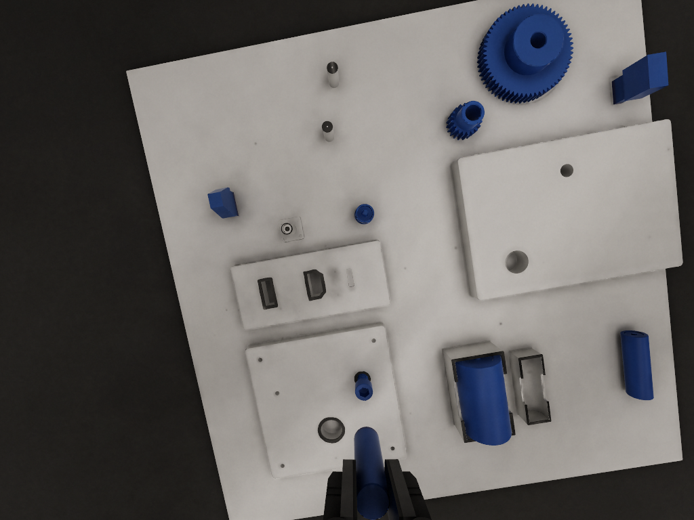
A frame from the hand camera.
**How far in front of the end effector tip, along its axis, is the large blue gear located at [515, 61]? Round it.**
0.03 m

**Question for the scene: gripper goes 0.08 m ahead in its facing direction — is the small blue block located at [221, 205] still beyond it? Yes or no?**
no

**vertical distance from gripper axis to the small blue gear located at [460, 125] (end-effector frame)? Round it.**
up 0.21 m

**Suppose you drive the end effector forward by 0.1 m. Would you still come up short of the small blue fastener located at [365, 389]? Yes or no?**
no

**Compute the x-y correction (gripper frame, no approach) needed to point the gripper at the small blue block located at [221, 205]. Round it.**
left 0.10 m; up 0.15 m

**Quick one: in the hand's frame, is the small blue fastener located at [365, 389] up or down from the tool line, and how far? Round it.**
up 0.02 m

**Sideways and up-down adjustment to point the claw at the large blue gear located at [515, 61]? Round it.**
right 0.10 m; up 0.25 m

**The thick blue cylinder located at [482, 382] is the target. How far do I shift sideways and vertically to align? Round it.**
right 0.08 m; up 0.03 m

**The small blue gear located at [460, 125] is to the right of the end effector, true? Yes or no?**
yes

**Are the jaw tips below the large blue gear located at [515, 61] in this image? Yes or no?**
yes

